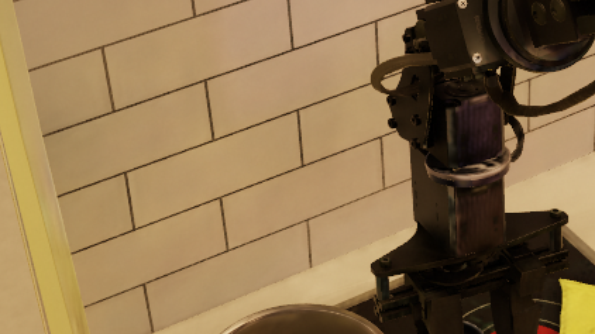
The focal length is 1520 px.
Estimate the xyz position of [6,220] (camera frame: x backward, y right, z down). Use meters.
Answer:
(-2.021, -0.385, 0.071)

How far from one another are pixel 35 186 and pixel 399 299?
0.585 feet

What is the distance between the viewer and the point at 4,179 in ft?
6.867

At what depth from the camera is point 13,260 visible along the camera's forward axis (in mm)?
1954

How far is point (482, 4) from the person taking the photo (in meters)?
0.590

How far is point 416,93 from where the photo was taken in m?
0.671

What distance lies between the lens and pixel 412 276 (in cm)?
71.9

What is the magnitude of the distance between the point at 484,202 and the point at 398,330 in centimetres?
13.5

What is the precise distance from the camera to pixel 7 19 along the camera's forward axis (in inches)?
23.70

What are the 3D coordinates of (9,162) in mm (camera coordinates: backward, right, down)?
(-720, -136, -2)

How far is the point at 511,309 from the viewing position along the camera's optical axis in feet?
2.382

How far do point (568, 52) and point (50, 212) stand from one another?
0.764ft

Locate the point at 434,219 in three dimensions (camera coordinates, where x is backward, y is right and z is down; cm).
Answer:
(-71.4, 6.5, 2.5)

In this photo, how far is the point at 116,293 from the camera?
799 millimetres

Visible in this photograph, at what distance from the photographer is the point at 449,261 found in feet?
2.310
